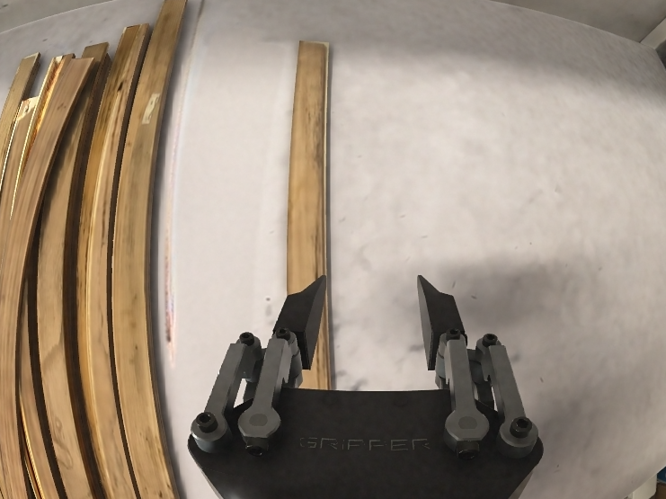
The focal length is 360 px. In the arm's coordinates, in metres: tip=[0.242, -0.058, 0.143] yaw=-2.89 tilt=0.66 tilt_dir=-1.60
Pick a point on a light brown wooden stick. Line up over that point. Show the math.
Light brown wooden stick: pixel (21, 234)
Spot straight below the gripper: (349, 293)
Error right in the picture ≈ -0.284 m
Error up in the picture ≈ 0.013 m
Picture right, in the arm's axes = (cos(yaw), sin(yaw)) = (cos(-2.89), sin(-2.89)) = (-0.969, -0.249)
Picture up, in the arm's axes = (-sin(yaw), cos(yaw)) = (0.249, -0.969)
Move = error right · picture right + error up · picture up = -0.284 · (-0.969, -0.249) + 0.013 · (0.249, -0.969) = (0.278, 0.058) m
Goal = tip + move = (0.242, -0.058) + (0.278, 0.058) = (0.520, 0.000) m
Length of the move = √(0.278² + 0.058²) = 0.284 m
Lined up to begin with (within 0.02 m)? 0.284 ≥ 0.02, so no
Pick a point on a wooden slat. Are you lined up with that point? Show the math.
Wooden slat: pixel (92, 288)
Spot straight below the gripper: (349, 293)
Error right in the picture ≈ -0.210 m
Error up in the picture ≈ -0.017 m
Picture right, in the arm's axes = (cos(yaw), sin(yaw)) = (cos(-2.89), sin(-2.89)) = (-0.969, -0.249)
Picture up, in the arm's axes = (-sin(yaw), cos(yaw)) = (0.249, -0.969)
Move = error right · picture right + error up · picture up = -0.210 · (-0.969, -0.249) + (-0.017) · (0.249, -0.969) = (0.199, 0.069) m
Goal = tip + move = (0.242, -0.058) + (0.199, 0.069) = (0.441, 0.011) m
Length of the move = √(0.199² + 0.069²) = 0.211 m
Lined up (within 0.02 m)? 0.211 ≥ 0.02, so no
